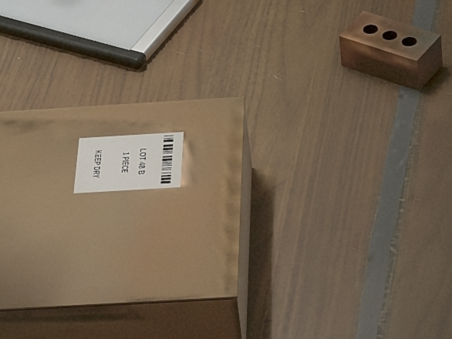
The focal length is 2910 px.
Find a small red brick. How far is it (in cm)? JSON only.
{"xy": [390, 42], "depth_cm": 217.8}
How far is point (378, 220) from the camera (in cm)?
207.2
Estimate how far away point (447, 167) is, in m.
2.11
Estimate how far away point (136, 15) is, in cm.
228.0
